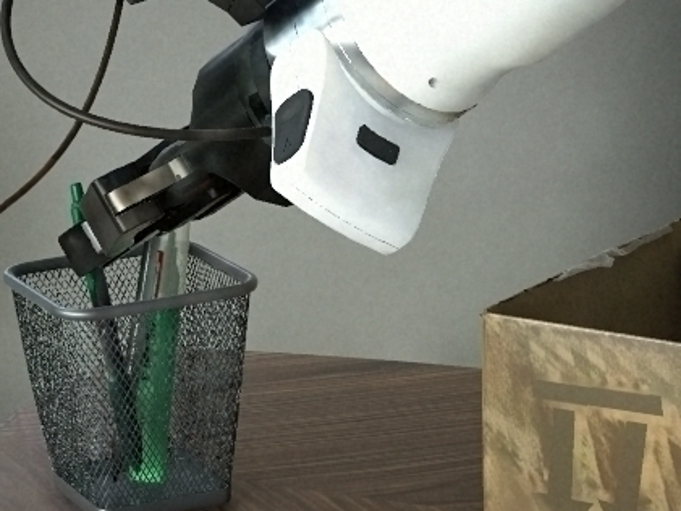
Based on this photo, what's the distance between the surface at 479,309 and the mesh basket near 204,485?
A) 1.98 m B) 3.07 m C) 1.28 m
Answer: A)
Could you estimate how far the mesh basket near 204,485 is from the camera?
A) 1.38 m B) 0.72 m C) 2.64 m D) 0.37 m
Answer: A)
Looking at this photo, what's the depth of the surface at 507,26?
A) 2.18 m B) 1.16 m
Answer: B)
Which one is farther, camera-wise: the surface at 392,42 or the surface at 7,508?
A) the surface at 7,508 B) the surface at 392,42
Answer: A)
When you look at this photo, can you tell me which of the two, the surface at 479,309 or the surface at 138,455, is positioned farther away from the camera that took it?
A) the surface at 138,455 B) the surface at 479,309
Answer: B)
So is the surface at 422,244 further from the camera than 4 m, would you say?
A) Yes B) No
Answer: B)
